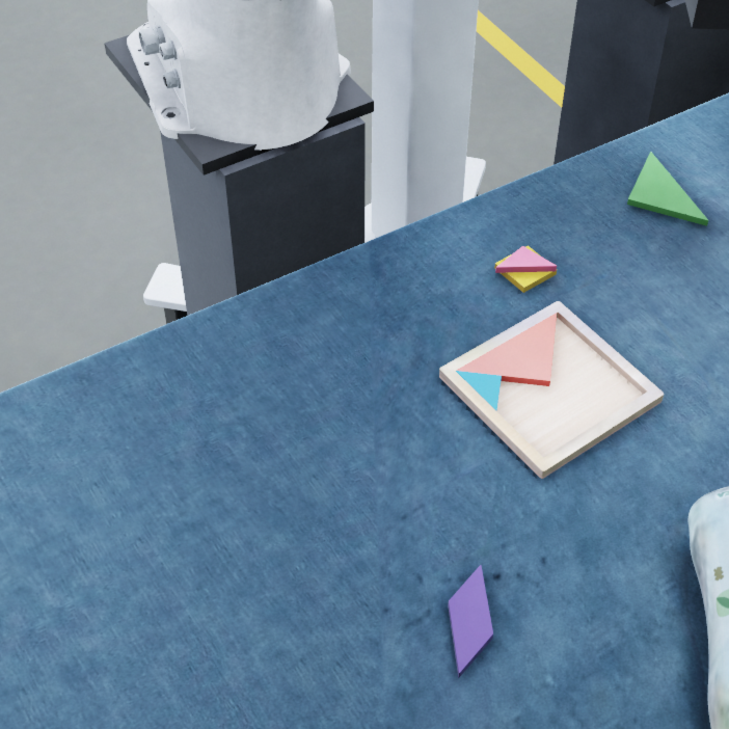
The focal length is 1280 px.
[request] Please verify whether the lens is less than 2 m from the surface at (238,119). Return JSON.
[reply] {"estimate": true}
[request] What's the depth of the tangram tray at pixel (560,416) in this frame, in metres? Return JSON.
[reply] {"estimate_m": 0.91}
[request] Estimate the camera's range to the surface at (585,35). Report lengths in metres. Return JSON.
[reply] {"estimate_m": 1.40}
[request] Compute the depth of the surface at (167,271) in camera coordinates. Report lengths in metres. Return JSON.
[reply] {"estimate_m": 1.74}
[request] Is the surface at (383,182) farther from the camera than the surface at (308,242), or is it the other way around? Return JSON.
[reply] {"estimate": "surface at (383,182)"}
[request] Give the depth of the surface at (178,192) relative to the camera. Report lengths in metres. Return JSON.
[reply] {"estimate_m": 1.23}
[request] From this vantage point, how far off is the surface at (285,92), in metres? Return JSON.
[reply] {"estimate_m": 1.07}
